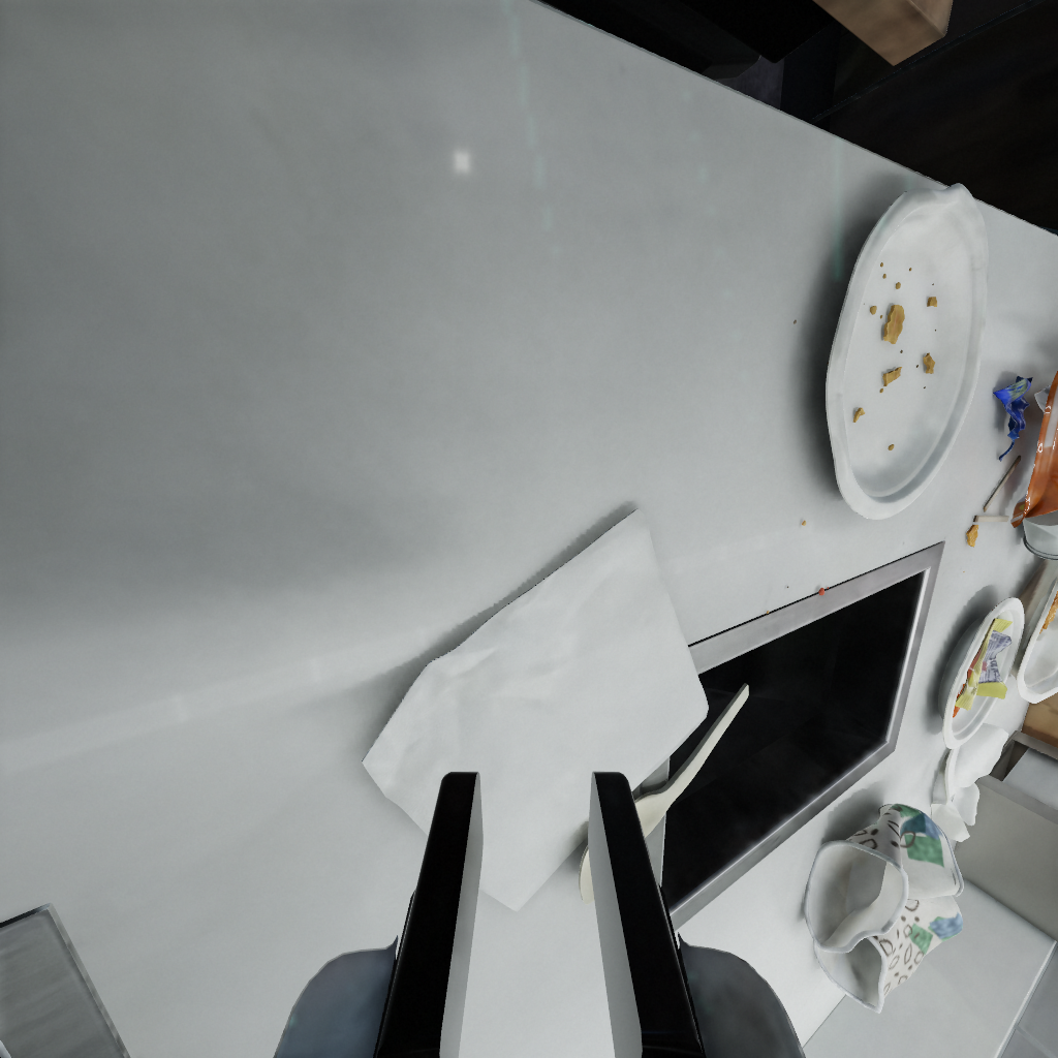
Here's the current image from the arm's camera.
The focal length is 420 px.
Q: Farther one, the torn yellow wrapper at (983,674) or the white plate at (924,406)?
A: torn yellow wrapper
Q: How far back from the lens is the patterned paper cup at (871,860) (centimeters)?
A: 36.6
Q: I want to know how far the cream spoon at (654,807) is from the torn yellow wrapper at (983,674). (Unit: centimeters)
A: 41.2
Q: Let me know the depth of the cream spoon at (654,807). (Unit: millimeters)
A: 198
